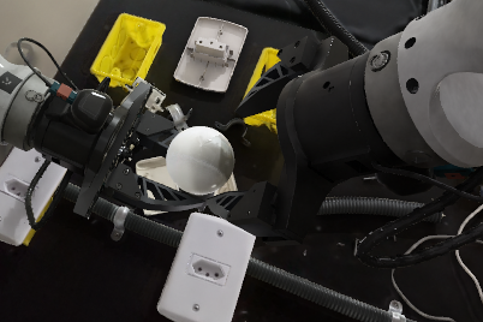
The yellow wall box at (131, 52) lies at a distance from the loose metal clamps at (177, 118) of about 138 mm.
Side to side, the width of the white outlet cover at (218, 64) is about 78 mm.
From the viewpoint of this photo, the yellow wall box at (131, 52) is 777 mm away.
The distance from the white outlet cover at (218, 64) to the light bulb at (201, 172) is 339 mm.
